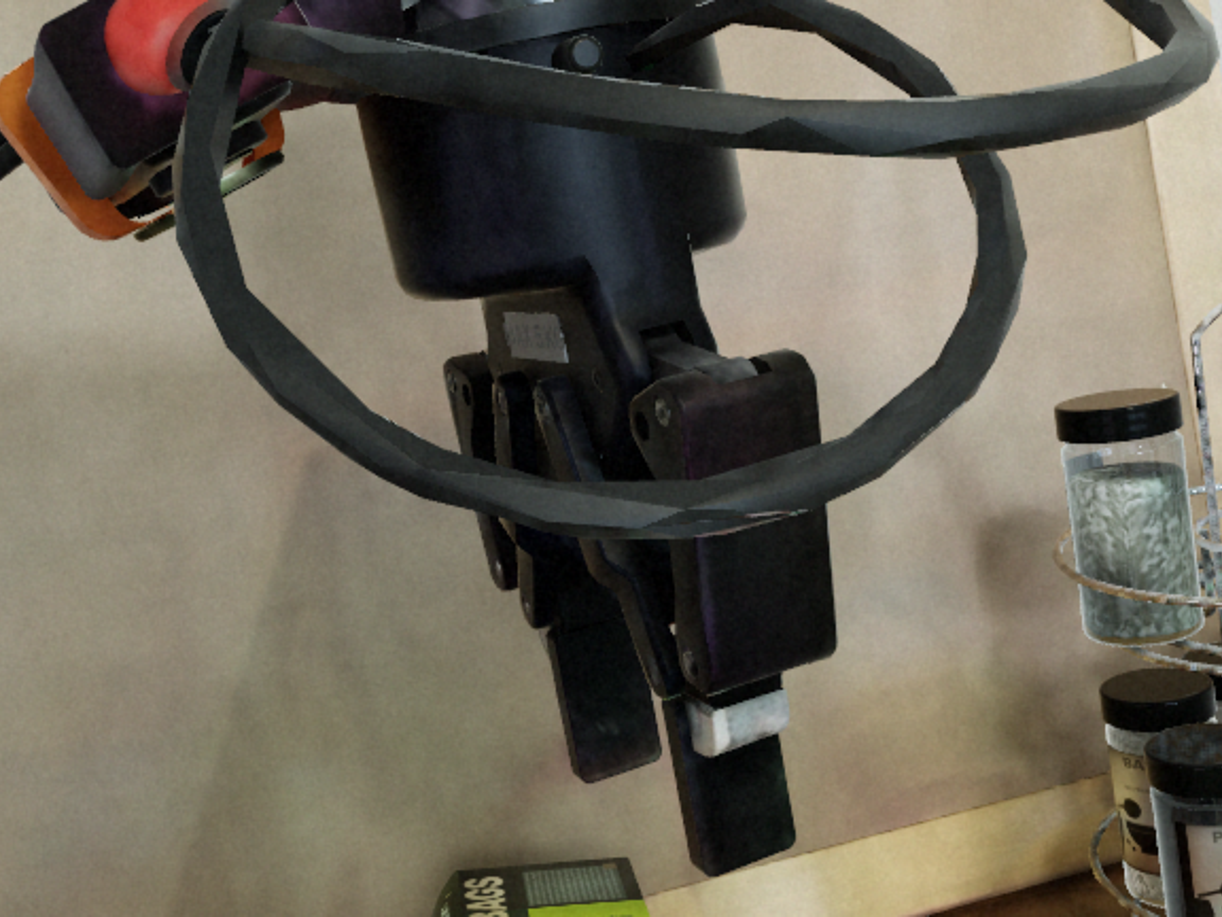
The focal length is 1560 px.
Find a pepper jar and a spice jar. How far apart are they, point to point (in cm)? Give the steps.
Pepper jar: at (1203, 854), depth ≈ 55.8 cm
Spice jar: at (1142, 529), depth ≈ 56.4 cm
Offset in the image plane ≈ 11.8 cm
Depth offset = 56.4 - 55.8 = 0.6 cm
Total distance = sqrt(offset in the image plane^2 + depth offset^2) = sqrt(11.8^2 + 0.6^2) = 11.8 cm
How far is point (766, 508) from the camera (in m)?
0.146
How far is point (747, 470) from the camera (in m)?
0.149
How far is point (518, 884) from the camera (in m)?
0.606
